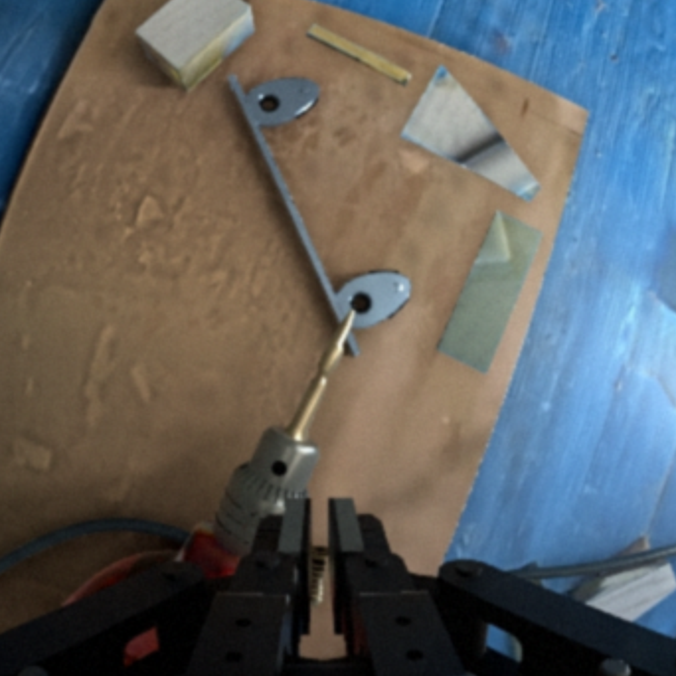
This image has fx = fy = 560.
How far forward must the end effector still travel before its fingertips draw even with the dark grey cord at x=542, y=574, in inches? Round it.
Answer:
4 inches
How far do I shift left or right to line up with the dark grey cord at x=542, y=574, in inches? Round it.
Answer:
Right by 4 inches
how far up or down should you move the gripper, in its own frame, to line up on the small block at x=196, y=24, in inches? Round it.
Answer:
Up by 7 inches
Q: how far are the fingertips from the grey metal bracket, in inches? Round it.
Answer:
5 inches
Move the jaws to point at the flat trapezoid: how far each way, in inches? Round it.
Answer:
Right by 3 inches / up by 5 inches
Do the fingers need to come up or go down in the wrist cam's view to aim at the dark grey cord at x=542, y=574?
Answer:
Down
